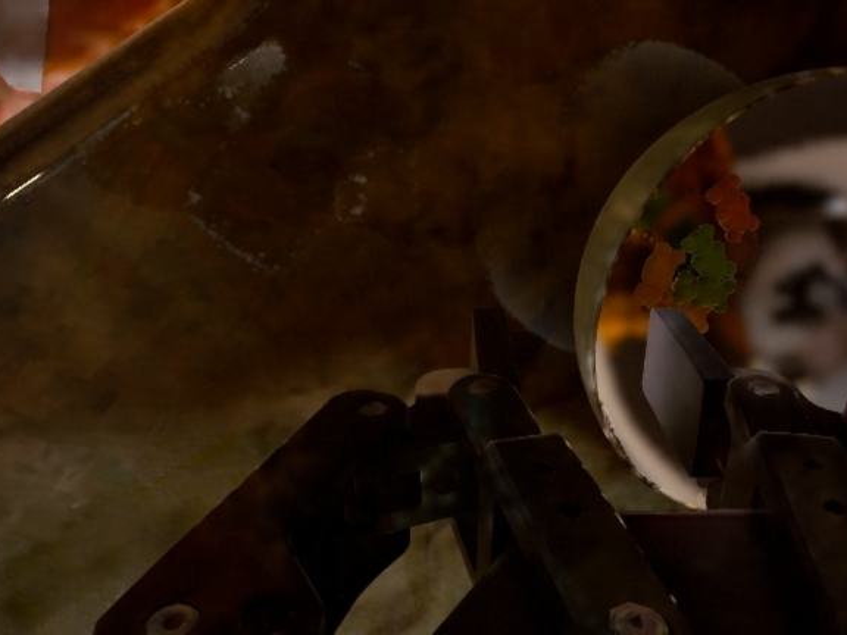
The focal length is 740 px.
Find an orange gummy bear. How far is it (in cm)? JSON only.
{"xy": [662, 260], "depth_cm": 22.7}
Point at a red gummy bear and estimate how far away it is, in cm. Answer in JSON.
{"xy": [733, 222], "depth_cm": 22.7}
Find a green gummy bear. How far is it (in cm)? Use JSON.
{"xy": [680, 293], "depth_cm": 23.3}
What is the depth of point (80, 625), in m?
0.240
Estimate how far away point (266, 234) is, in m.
0.205
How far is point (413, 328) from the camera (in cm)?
22.7
